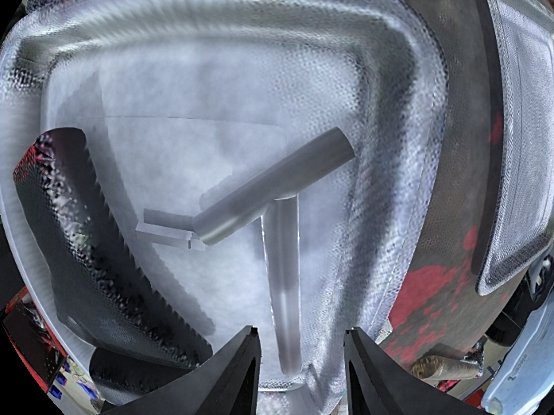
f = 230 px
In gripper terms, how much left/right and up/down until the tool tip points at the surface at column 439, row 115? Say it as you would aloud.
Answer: Five centimetres to the right / eight centimetres up.
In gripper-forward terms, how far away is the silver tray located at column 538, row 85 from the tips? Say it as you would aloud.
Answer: Eight centimetres.
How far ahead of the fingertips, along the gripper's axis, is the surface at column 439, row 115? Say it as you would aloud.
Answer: Two centimetres.
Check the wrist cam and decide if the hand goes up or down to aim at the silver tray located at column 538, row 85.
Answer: Up.
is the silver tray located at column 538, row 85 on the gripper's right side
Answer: Yes.
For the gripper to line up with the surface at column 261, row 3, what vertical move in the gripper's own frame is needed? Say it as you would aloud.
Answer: Thirteen centimetres up.
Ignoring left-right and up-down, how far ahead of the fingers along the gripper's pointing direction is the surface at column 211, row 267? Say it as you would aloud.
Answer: Five centimetres.
